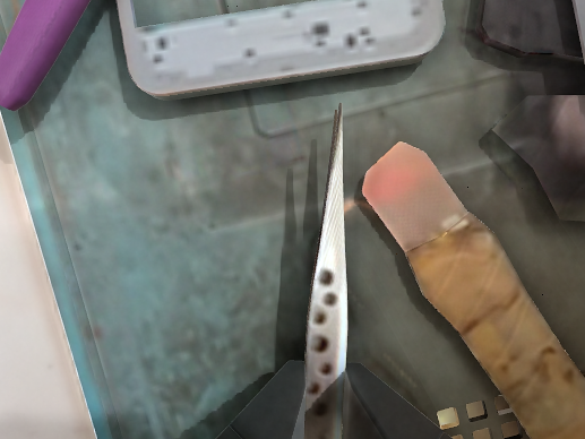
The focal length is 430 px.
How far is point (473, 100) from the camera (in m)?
0.107
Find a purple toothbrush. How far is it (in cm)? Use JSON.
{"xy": [25, 40], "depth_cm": 9.2}
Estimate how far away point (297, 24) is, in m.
0.099
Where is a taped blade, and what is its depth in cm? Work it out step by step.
Pixel: (454, 237)
Endpoints: (462, 338), (529, 295)
Apparent span = sqrt((529 - 462)**2 + (338 - 295)**2) = 80 px
Real span ~ 2.0 cm
Distance from the camera = focal length * real span / apparent span = 430 * 2.0 / 80 = 10.8 cm
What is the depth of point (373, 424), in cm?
7.3
